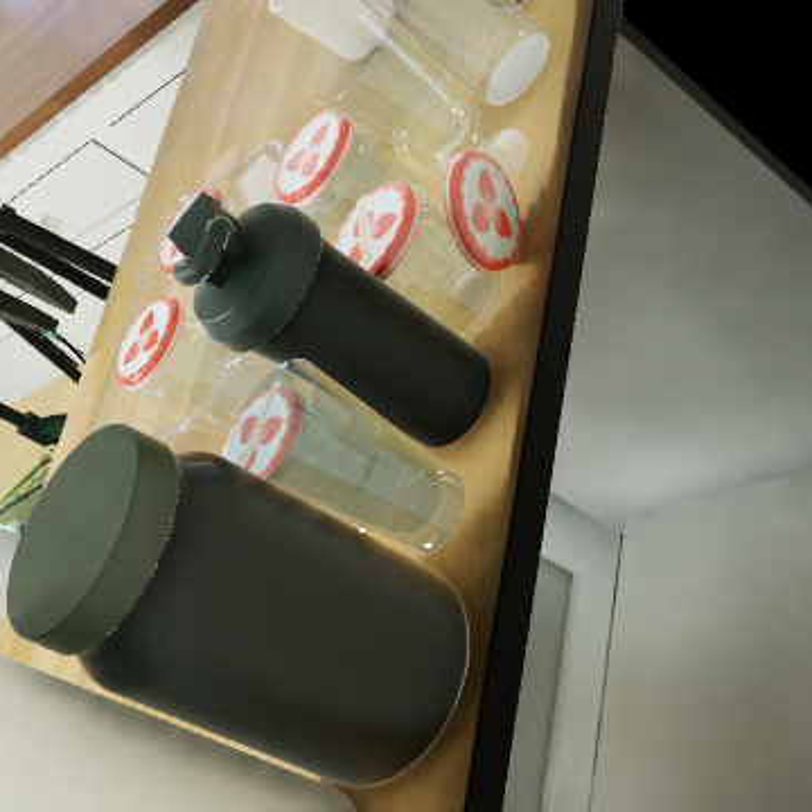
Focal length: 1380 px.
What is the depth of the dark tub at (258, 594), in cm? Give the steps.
True span ≈ 13.1 cm
Edges: (235, 741), (344, 521)
Span in the image = √((344 - 235)² + (741 - 521)²) = 246 px
Depth = focal length · true span / span in the image = 1380 · 13.1 / 246 = 73.5 cm
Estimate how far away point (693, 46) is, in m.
1.15
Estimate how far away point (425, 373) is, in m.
0.84
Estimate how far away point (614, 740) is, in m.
1.65
